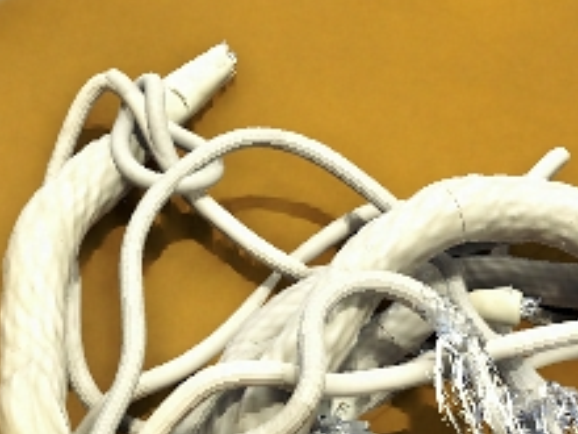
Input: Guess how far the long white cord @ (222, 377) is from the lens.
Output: around 298 mm
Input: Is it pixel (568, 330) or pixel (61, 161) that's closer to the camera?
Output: pixel (568, 330)
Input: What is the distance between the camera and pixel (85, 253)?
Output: around 387 mm
